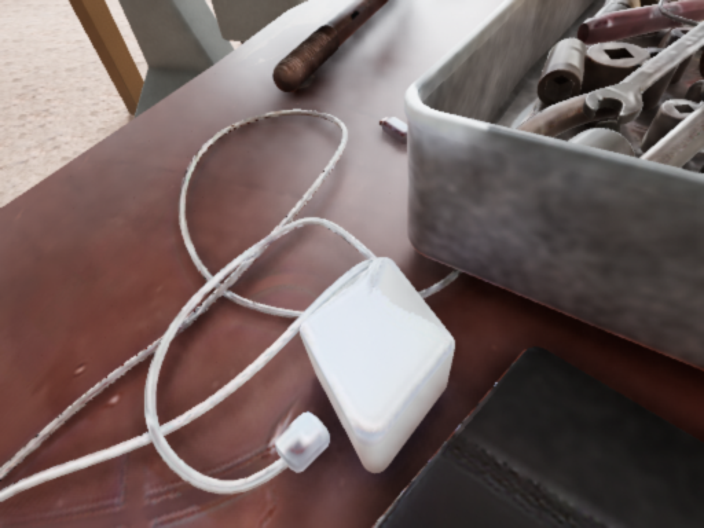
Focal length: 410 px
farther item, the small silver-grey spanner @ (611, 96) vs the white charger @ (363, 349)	the small silver-grey spanner
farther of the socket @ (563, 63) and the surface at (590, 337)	the socket @ (563, 63)
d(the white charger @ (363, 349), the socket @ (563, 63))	0.155 m
